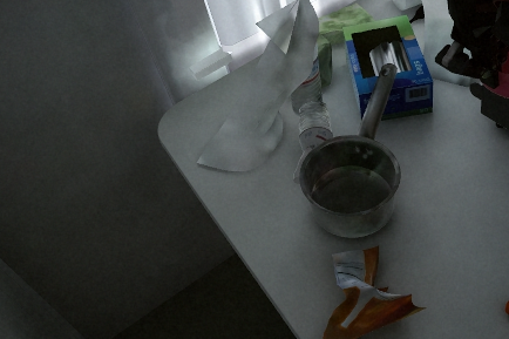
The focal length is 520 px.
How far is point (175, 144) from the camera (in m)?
1.04
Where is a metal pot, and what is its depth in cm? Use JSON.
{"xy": [360, 190], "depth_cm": 85.6}
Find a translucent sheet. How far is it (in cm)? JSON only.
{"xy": [267, 95], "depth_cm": 93.5}
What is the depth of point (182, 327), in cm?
155.6
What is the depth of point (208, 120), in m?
1.07
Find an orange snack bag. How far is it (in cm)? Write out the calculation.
Pixel: (377, 305)
Edge pixels: (345, 252), (377, 329)
Size in pixels = sqrt((377 - 345)^2 + (329 - 252)^2) = 83 px
Real size ≈ 11.3 cm
Distance = focal length * real size / size in pixels = 520 * 11.3 / 83 = 70.8 cm
